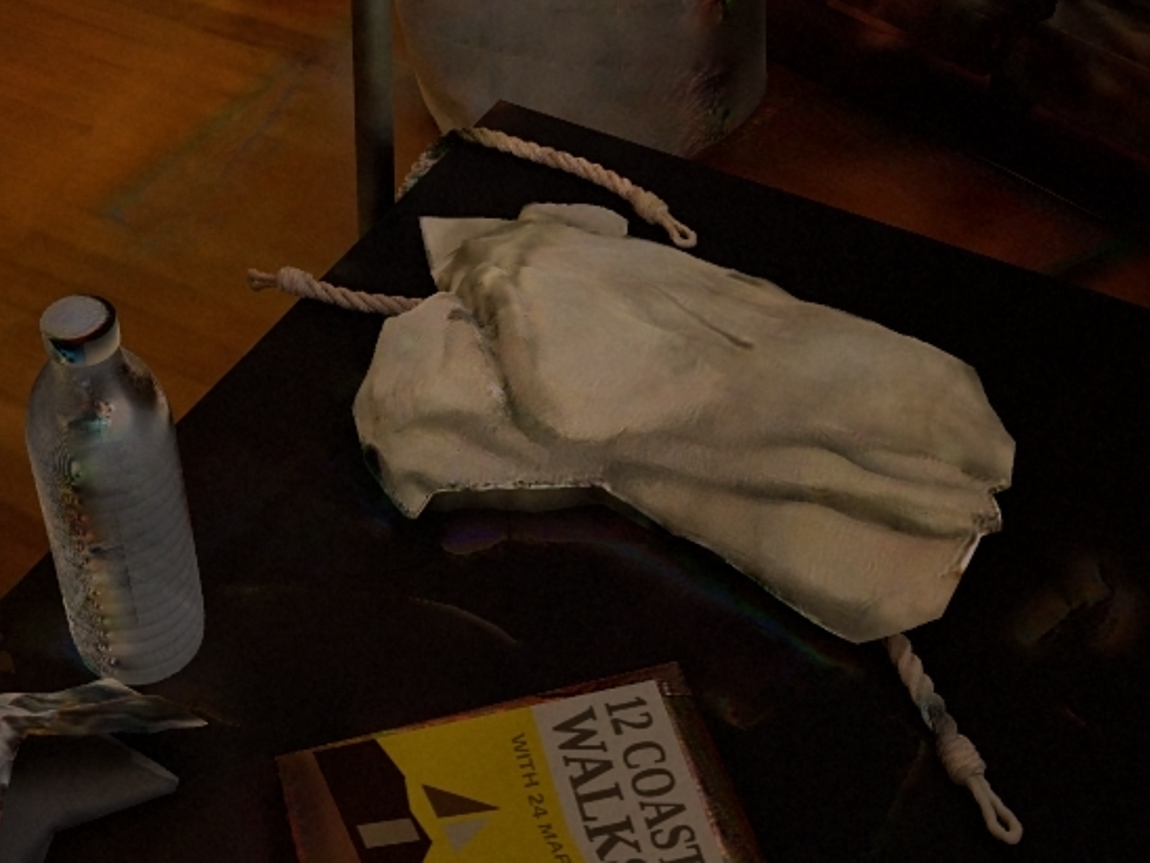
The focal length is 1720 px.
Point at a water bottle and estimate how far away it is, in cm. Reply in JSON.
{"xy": [141, 637], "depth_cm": 76.9}
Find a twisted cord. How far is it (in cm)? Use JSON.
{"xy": [928, 702], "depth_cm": 75.8}
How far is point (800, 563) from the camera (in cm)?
79.8
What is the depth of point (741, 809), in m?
0.712
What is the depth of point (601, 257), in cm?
95.5
